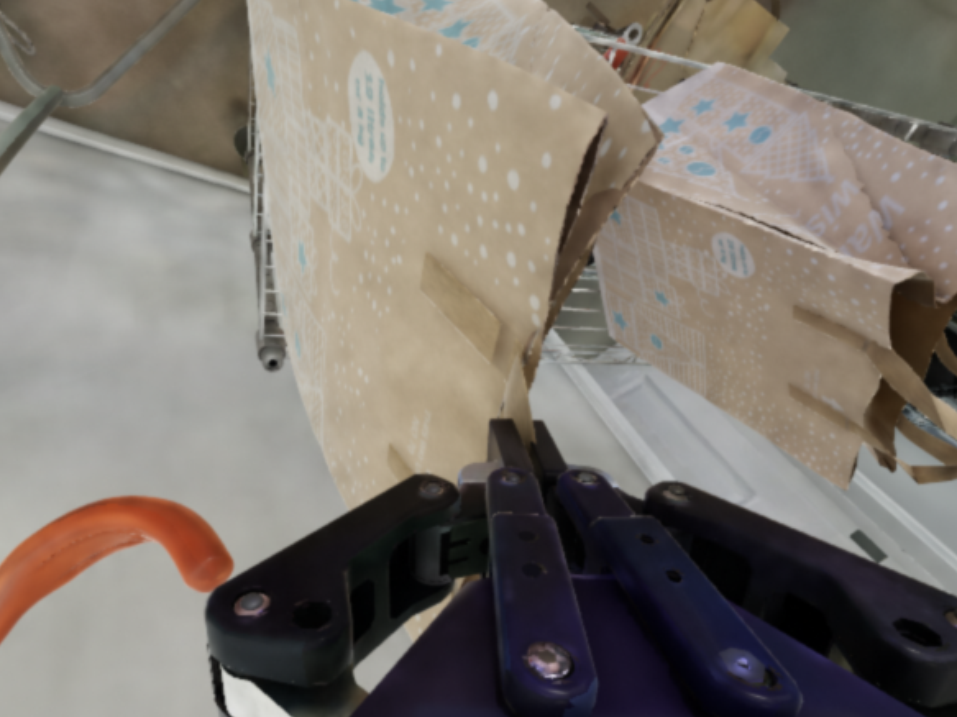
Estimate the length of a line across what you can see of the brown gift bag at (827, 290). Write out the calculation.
Real span ≈ 30.3 cm
Opposite edges: (763, 436), (896, 137)
Apparent span = sqrt((896 - 763)^2 + (436 - 137)^2) = 327 px
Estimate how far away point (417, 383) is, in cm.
25.0
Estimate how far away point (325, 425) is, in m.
0.394
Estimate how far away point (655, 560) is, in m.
0.090
